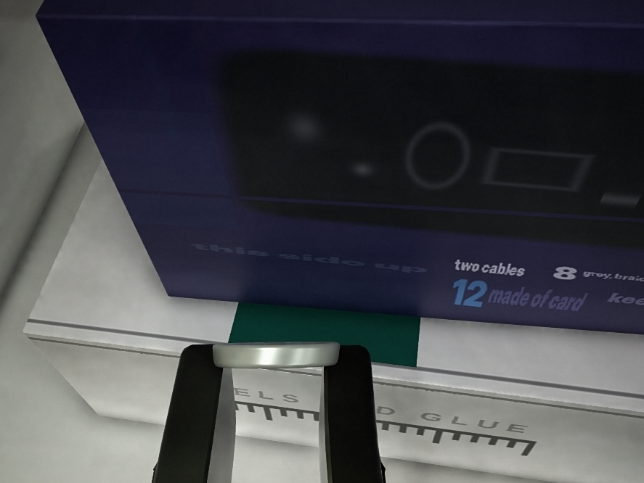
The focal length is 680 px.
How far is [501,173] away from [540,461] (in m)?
0.123

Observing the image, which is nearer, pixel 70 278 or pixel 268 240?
pixel 268 240

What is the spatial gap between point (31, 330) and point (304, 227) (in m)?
0.099

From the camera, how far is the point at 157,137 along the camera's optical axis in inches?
6.00

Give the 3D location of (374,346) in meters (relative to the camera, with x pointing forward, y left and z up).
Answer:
(0.199, -0.015, -0.031)

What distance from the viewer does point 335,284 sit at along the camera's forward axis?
19.5 cm

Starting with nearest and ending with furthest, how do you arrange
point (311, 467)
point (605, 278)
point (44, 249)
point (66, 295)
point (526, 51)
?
point (526, 51) < point (605, 278) < point (66, 295) < point (311, 467) < point (44, 249)

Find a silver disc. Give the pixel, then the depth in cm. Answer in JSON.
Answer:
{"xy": [298, 357], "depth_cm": 9.3}

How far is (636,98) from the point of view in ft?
0.417

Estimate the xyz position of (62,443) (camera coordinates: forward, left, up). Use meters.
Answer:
(0.263, 0.101, -0.079)

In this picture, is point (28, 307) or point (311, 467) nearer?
point (311, 467)

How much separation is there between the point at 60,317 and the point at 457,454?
14.0 cm

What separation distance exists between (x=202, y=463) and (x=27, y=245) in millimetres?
270

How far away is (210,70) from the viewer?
134 mm

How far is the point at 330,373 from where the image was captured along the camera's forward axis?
97 mm

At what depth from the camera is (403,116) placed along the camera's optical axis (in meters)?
0.138

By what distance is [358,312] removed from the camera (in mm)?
206

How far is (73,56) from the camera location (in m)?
0.136
